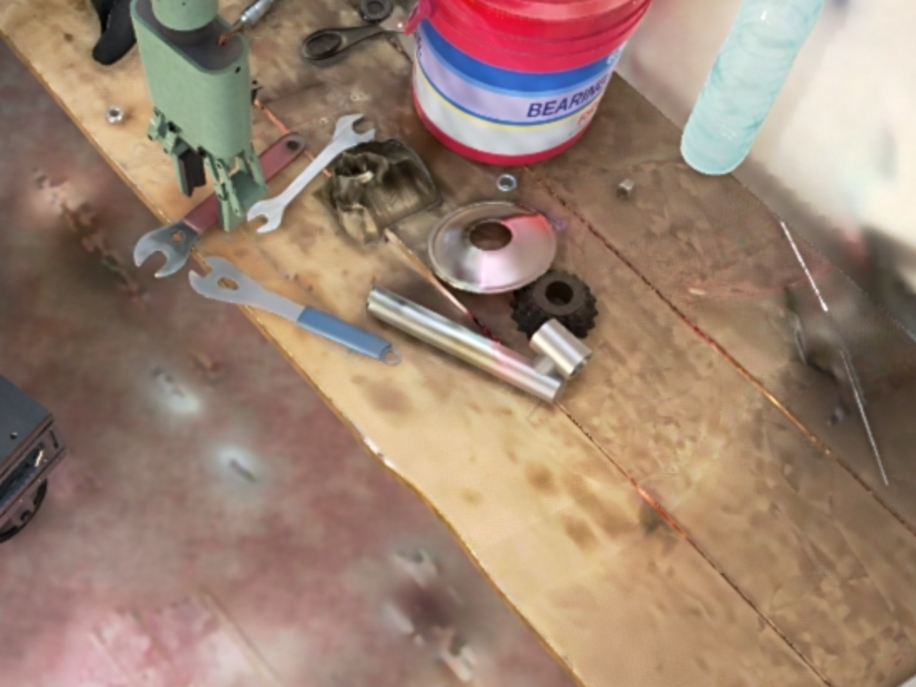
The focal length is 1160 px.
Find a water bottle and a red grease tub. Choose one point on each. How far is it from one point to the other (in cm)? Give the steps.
Water bottle: at (773, 12), depth ≈ 87.1 cm
Red grease tub: at (485, 74), depth ≈ 94.1 cm
Gap across the image ≈ 20.5 cm
Depth gap = 94.1 − 87.1 = 7.0 cm
Total distance = √(gap across the image² + depth gap²) = √(20.5² + 7.0²) = 21.7 cm
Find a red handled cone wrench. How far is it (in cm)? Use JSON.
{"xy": [191, 228], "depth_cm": 102.3}
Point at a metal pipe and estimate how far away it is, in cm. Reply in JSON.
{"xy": [453, 338], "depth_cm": 95.5}
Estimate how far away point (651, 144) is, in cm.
105.2
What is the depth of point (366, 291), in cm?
100.1
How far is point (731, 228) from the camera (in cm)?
101.7
